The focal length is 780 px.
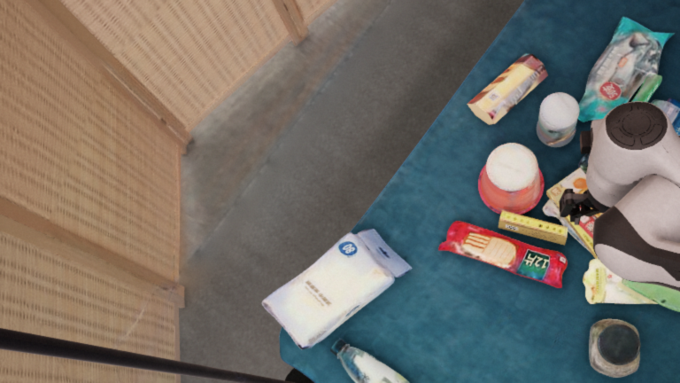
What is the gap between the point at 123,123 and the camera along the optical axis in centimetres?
204.3

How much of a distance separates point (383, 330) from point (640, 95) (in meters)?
0.638

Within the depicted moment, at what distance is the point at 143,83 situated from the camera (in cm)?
212.5

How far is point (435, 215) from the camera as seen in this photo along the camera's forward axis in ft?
4.897

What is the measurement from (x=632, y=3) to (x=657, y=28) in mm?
72

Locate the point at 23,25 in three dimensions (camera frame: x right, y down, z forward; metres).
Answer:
(-0.649, -0.340, 1.607)

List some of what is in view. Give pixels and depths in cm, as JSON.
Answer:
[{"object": "whitish cylindrical container", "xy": [560, 139], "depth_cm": 144.8}, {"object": "red tapered container", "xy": [521, 187], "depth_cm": 136.6}, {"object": "red cracker package", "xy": [490, 247], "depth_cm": 141.4}]

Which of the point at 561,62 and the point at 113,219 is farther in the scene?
the point at 113,219

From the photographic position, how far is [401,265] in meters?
1.440

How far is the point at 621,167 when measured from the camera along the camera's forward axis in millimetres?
960

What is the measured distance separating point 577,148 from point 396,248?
391 mm

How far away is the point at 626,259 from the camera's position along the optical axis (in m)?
0.922

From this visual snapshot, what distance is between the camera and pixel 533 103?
152.0 centimetres

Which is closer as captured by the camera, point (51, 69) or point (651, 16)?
point (651, 16)

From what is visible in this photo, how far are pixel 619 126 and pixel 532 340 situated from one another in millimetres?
571

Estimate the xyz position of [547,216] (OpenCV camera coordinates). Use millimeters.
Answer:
(385, 47, 1453)

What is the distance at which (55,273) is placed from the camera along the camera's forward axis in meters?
1.642

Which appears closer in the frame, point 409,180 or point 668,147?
point 668,147
